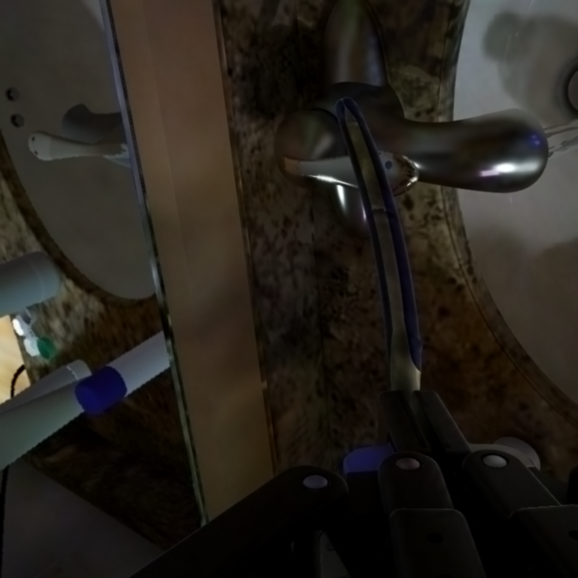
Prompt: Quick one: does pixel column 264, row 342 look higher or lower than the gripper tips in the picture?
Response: higher

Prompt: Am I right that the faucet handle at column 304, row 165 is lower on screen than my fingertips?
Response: no

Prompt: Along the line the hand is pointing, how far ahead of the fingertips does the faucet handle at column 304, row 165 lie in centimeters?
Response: approx. 17.7 centimetres

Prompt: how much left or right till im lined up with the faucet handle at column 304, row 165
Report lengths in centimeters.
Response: left 2.1 centimetres

